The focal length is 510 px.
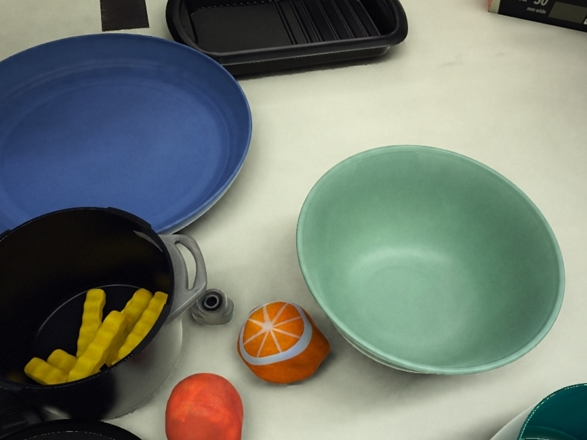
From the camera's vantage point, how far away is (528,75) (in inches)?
22.10

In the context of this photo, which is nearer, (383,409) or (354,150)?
(383,409)

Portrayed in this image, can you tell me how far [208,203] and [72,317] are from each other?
125mm

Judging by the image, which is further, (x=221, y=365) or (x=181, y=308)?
(x=221, y=365)

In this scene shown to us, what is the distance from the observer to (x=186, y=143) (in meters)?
0.461

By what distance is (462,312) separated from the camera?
0.369 m

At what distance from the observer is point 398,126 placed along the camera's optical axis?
50.3 cm

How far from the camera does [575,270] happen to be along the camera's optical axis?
0.413 meters

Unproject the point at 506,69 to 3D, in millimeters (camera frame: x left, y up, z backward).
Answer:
(-238, 168, -566)

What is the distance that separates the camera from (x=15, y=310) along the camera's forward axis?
0.334m

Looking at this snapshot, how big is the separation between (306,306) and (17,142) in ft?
0.944

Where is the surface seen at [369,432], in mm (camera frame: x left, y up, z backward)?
(-50, -139, -331)

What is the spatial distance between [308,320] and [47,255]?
175 mm

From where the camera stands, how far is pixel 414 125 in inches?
19.86

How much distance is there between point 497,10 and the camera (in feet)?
2.053

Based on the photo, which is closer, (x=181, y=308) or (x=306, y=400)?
(x=181, y=308)

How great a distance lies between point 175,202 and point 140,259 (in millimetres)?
79
